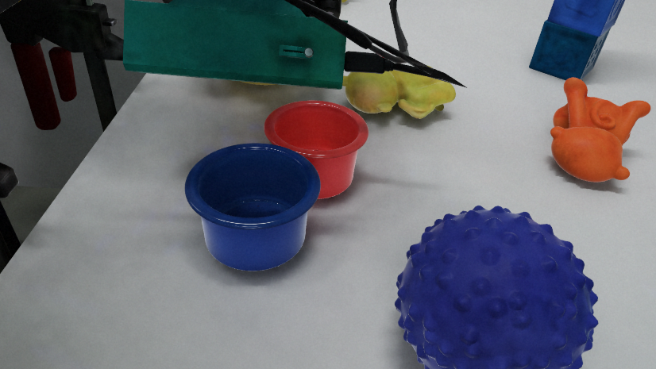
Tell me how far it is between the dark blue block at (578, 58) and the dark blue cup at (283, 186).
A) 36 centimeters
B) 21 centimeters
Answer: A
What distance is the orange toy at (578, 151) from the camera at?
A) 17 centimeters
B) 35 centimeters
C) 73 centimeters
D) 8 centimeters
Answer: B
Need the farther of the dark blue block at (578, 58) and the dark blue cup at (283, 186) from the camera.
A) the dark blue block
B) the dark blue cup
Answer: A
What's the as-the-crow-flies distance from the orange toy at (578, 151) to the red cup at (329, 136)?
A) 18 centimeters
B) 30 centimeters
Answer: A
